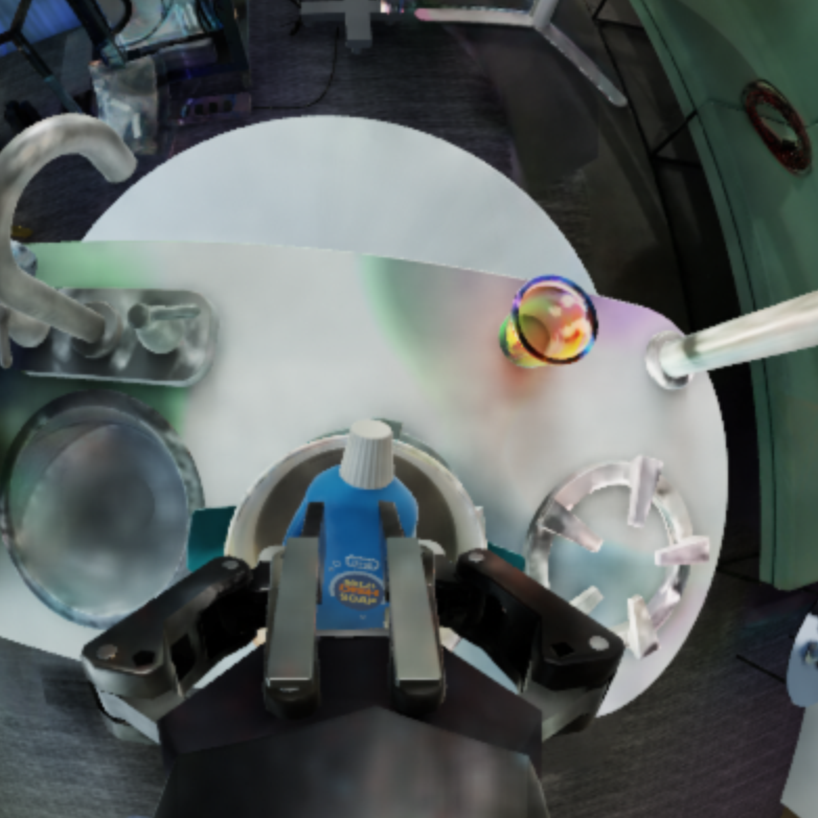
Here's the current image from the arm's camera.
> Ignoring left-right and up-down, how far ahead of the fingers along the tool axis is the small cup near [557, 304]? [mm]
122 mm
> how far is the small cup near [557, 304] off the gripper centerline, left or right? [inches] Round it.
right 5 in
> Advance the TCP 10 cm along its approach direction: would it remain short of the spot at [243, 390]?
yes
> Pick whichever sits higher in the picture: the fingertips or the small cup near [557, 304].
the small cup near [557, 304]
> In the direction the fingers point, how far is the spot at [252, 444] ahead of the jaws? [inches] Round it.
5 in
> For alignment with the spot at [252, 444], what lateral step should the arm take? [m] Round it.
left 0.06 m
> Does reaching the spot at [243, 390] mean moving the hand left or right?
left
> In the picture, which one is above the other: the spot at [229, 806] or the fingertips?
the fingertips
